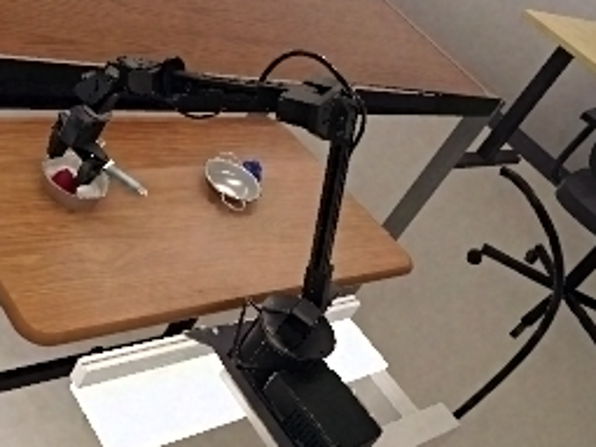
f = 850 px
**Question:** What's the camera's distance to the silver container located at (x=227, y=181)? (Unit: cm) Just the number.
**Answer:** 135

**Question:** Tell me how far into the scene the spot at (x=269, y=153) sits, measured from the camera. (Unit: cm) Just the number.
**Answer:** 151

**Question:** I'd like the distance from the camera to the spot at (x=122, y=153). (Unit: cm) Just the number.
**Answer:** 127

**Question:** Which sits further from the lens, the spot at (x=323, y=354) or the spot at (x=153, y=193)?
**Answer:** spot at (x=153, y=193)

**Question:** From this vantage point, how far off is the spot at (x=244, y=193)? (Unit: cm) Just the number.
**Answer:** 135

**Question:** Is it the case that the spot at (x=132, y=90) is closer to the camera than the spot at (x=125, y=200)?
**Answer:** yep

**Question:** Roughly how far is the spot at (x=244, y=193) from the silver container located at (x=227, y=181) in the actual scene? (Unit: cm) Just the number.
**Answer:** 3

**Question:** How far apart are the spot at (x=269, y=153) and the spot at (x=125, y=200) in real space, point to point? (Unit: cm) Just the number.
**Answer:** 39

